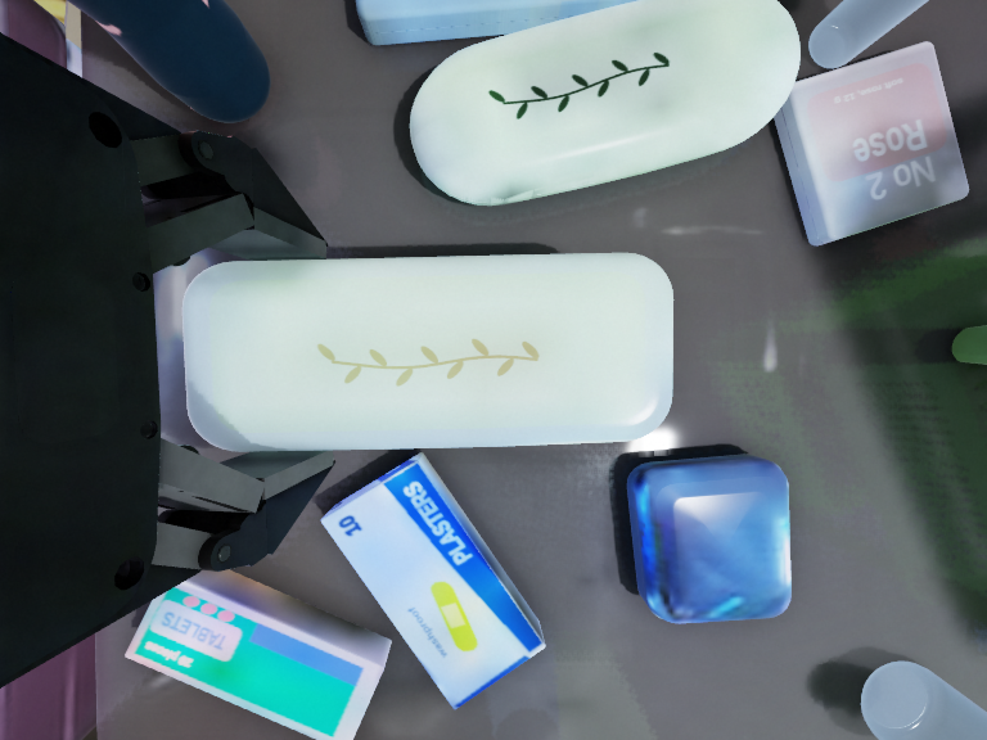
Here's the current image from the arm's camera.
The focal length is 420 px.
which direction should the robot hand go, and how much, to face the pale pink square box seen at (895, 156) straight on right: 9.4 inches and up: 3.4 inches
How far apart are the jaw tips and the pale oval case seen at (717, 70)? around 7.6 inches
What translation of the gripper, in its own frame, lands the fingertips on the shiny blue block seen at (695, 546)? right: 6.0 inches, down: 3.1 inches and forward: 1.3 inches
Forward distance along the tool axis, fingertips to the pale pink square box seen at (895, 156)? around 2.5 inches
